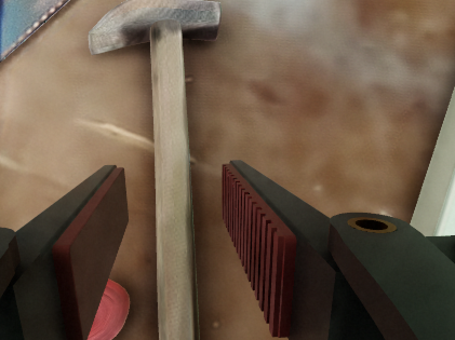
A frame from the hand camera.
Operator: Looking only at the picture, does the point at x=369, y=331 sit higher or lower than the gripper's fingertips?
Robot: In the picture, the point at x=369, y=331 appears lower than the gripper's fingertips.
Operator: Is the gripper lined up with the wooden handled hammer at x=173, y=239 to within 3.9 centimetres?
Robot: Yes
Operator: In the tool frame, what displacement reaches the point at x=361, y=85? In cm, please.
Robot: The TCP reaches the point at x=361, y=85 after a tool-frame translation of 10.1 centimetres to the right, 4.1 centimetres up and 6.6 centimetres forward.
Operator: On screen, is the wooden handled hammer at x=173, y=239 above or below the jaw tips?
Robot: The wooden handled hammer at x=173, y=239 appears below the jaw tips in the picture.
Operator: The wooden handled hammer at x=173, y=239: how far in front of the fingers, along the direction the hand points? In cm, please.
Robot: The remaining forward travel before the fingers are even with the wooden handled hammer at x=173, y=239 is 1.9 centimetres.
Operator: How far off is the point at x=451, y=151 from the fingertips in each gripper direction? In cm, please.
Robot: The three-part move needed to put the fingertips on the point at x=451, y=151 is 13.2 centimetres to the right, 1.0 centimetres up and 3.5 centimetres forward.
